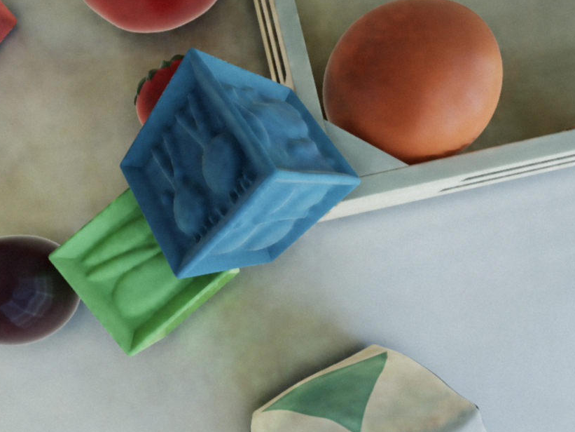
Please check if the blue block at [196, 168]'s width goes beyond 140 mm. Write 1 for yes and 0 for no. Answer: 0
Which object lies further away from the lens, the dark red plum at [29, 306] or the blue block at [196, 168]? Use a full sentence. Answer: Of the dark red plum at [29, 306] and the blue block at [196, 168], the more distant from the viewpoint is the dark red plum.
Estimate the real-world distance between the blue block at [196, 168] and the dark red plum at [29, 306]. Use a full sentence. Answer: Measured in 3D, the distance from the blue block at [196, 168] to the dark red plum at [29, 306] is 99 mm.
